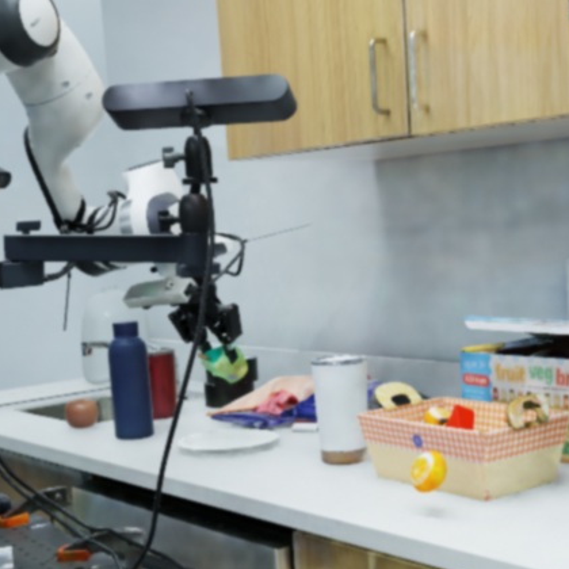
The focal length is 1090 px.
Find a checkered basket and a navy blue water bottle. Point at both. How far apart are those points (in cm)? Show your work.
Checkered basket: at (386, 434), depth ≈ 155.0 cm
Navy blue water bottle: at (125, 386), depth ≈ 199.2 cm
Gap across the image ≈ 46.8 cm
Depth gap = 199.2 - 155.0 = 44.2 cm
Total distance = √(gap across the image² + depth gap²) = √(46.8² + 44.2²) = 64.4 cm
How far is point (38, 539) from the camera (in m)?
1.345
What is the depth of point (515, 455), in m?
1.446
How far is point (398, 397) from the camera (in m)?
2.092
